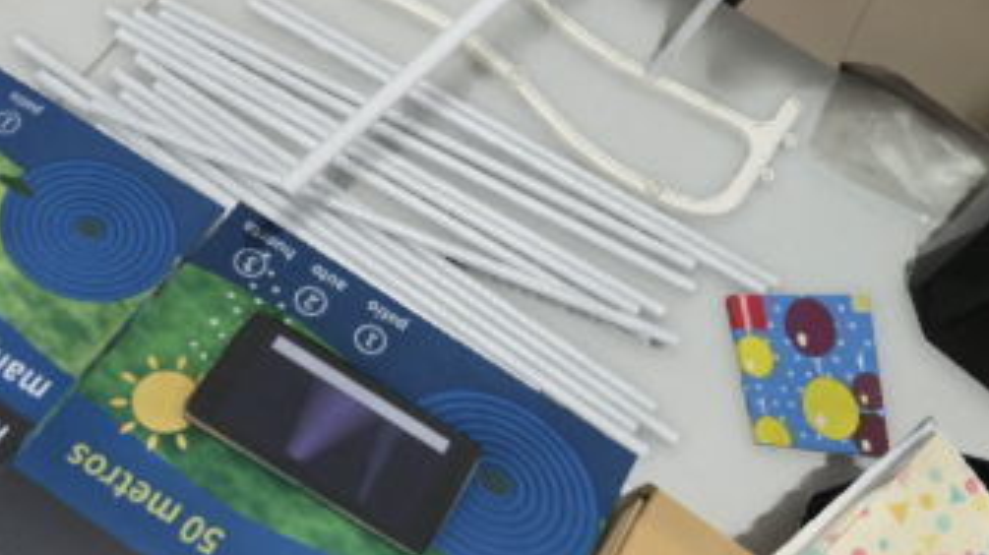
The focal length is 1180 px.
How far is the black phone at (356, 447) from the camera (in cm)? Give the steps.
True size ≈ 16.8 cm
Edge pixels: (215, 360), (451, 507)
Size in pixels = √((451 - 215)² + (507 - 360)²) = 278 px
Distance = focal length × true size / size in pixels = 1180 × 16.8 / 278 = 71.3 cm
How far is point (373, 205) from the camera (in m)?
0.938
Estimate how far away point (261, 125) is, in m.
0.947
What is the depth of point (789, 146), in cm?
104.0
